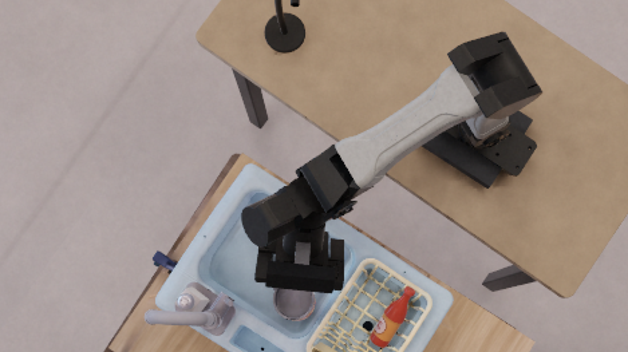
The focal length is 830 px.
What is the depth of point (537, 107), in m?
1.46
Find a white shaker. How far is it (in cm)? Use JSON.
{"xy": [197, 300], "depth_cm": 122.8}
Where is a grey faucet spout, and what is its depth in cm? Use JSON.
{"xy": [190, 320], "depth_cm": 113.8}
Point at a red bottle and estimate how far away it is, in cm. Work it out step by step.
Pixel: (387, 325)
Opposite edges: (377, 345), (409, 287)
Span in the image = sqrt((409 - 377)**2 + (345 - 287)**2) = 66 px
Actual span ~ 10.8 cm
Distance = focal length * actual span / span in the image = 830 * 10.8 / 66 = 135.8 cm
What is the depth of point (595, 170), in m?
1.45
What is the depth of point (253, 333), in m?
1.33
